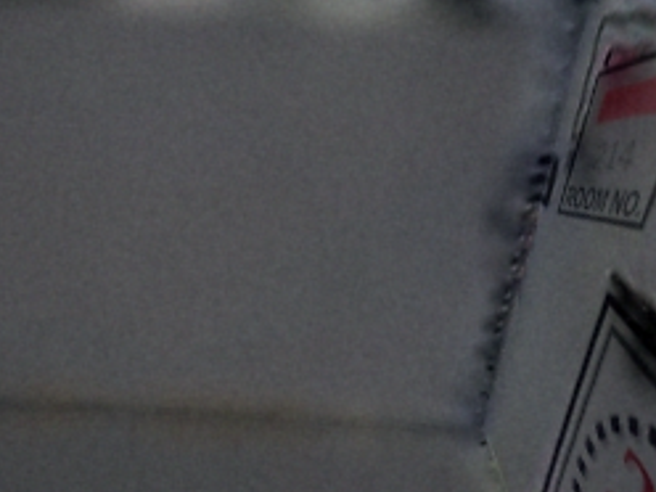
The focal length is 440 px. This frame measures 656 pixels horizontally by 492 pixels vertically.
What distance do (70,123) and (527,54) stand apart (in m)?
0.295

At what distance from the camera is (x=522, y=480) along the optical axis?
0.311 meters

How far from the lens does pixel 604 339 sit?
0.229 meters

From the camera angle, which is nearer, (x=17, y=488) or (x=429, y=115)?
(x=429, y=115)

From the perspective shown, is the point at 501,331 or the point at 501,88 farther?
the point at 501,331

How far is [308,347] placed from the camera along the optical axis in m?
0.352

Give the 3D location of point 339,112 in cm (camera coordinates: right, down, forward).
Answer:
(0.7, -8.8, 27.5)

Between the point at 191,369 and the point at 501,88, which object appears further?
the point at 191,369

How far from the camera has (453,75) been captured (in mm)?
266

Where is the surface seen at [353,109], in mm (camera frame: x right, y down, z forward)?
(15, -89, 274)

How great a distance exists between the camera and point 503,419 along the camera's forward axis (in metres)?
0.345

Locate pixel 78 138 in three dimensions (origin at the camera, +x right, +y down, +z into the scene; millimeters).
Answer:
(-169, -74, 280)

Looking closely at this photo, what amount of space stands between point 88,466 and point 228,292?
0.520ft

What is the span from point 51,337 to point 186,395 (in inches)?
4.58

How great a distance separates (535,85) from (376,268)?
6.21 inches

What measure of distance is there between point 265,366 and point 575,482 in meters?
0.211

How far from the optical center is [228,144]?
11.14 inches

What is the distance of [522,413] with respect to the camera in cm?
31.5

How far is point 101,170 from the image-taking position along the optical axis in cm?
28.9

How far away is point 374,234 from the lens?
12.26 inches

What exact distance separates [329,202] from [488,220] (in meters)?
0.111
